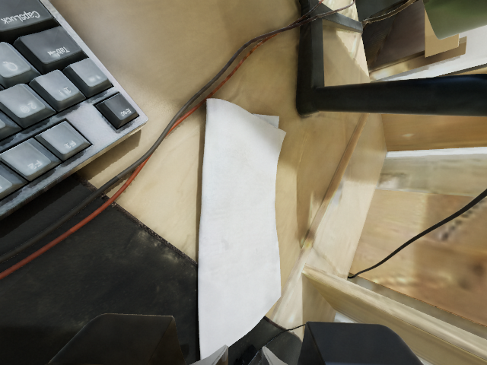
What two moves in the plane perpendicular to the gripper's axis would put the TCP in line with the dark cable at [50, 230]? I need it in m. Left 0.137 m / up 0.079 m
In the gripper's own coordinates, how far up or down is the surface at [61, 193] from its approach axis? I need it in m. Up 0.104 m
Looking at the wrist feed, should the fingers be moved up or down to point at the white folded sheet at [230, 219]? Up
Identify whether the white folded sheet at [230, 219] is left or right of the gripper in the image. Left
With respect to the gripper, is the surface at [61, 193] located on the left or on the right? Left
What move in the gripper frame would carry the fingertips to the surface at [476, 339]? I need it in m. Right 0.240 m / down 0.059 m / forward 0.069 m
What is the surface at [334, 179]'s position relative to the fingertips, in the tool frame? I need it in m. Right 0.203 m / up 0.075 m / forward 0.336 m
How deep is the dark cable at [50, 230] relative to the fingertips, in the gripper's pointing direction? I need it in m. Approx. 0.011 m
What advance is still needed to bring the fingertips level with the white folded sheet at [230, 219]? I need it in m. Approx. 0.105 m
